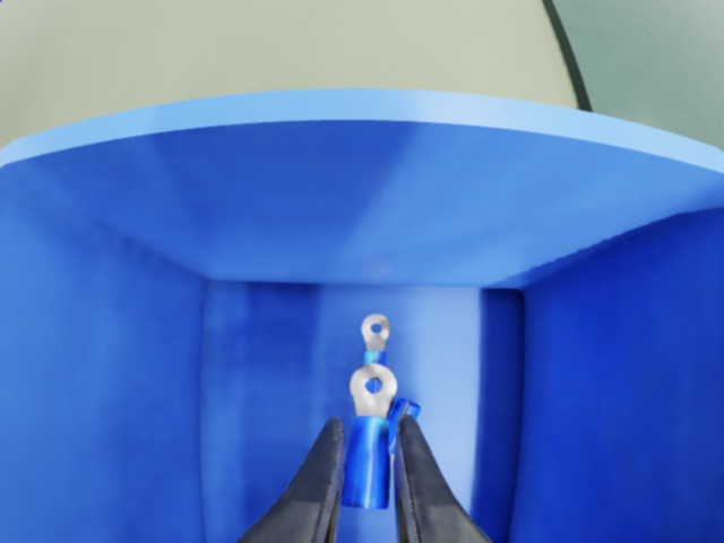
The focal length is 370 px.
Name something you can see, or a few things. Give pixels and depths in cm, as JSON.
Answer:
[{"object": "blue connector", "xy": [370, 431], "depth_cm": 9.1}]

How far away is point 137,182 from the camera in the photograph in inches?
2.74

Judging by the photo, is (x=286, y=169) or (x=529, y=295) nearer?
(x=286, y=169)

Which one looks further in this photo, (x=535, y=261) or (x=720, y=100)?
(x=720, y=100)

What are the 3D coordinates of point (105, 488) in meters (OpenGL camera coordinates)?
(-0.087, -0.074, -0.091)

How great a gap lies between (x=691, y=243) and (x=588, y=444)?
7.7 cm

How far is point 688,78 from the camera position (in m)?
0.209

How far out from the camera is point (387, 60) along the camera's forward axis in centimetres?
22.8

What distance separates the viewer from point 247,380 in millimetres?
172

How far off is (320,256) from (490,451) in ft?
0.414

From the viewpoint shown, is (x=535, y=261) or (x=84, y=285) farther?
(x=535, y=261)

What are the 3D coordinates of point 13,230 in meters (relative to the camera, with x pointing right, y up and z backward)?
(-0.087, 0.010, -0.064)

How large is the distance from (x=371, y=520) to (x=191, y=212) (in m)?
0.162

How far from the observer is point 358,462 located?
86mm

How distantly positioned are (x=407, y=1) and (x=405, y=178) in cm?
26.3

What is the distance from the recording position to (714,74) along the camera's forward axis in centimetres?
21.2

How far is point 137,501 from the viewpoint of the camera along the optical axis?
10.6 cm

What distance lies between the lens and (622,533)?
0.072 metres
